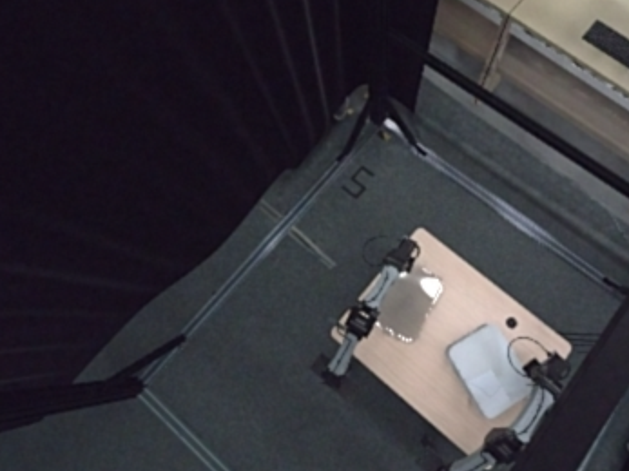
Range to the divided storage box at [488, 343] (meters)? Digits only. 1.48
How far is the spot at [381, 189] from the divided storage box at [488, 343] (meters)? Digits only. 1.21
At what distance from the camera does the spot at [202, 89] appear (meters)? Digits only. 1.55
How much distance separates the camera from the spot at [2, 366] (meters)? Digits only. 1.91
